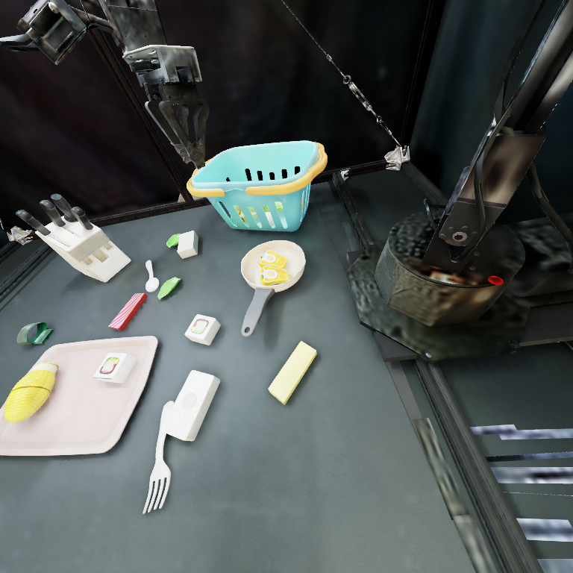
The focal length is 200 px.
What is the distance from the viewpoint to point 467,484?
7.14 inches

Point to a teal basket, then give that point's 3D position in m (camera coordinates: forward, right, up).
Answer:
[221, 167], at (0.483, -0.155, 0.283)

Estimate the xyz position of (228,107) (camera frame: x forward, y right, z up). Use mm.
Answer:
(459, -131, 405)

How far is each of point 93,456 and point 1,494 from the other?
0.111 metres

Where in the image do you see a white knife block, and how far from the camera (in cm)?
[98,248], 43.2 cm

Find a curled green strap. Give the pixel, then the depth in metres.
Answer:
(41, 331), 0.397 metres

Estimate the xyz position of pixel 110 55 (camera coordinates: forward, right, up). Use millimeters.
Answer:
(380, -328, 431)

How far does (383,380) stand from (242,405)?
6.99 inches

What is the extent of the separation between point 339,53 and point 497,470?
0.677m

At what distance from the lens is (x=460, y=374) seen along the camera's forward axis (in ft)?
0.785

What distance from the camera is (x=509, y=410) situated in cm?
21.2

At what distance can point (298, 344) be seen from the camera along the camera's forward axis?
0.295 meters

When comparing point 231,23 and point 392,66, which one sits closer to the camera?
point 231,23

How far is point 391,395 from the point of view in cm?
23.7

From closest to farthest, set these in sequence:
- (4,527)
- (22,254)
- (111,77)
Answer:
(4,527) < (111,77) < (22,254)

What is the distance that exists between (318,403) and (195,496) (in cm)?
15.9

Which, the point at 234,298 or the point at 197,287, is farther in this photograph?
the point at 197,287

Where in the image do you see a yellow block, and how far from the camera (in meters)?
(294, 374), 0.259 meters

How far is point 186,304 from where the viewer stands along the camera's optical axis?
1.251 feet

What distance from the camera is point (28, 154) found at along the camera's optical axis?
0.508m

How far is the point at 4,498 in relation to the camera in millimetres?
241
